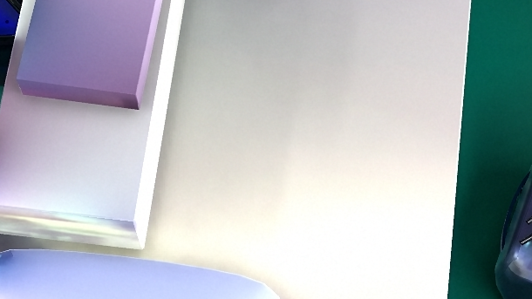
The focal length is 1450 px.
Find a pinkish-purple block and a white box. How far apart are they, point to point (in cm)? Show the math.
Pinkish-purple block: at (121, 2), depth ≈ 84.4 cm
White box: at (87, 156), depth ≈ 82.7 cm
Difference across the image ≈ 9.1 cm
Depth difference = 84.4 - 82.7 = 1.7 cm
Total distance = √(difference across the image² + depth difference²) = √(9.1² + 1.7²) = 9.3 cm
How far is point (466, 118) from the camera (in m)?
1.380
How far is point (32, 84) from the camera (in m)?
0.830
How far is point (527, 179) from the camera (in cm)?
128.3
